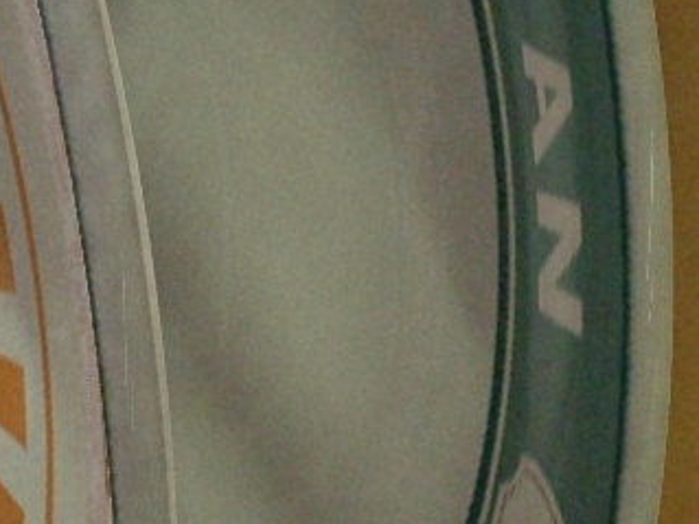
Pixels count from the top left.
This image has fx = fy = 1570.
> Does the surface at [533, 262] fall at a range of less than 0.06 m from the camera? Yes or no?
No
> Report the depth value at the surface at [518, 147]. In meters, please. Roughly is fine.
0.12
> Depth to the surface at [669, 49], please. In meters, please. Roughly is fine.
0.13
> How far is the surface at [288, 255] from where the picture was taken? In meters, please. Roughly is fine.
0.15
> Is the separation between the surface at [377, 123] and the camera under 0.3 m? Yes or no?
Yes
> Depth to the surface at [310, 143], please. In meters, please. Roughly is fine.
0.15
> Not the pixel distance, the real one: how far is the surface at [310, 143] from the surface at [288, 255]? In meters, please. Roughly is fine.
0.01
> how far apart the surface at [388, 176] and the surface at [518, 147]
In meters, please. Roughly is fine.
0.02
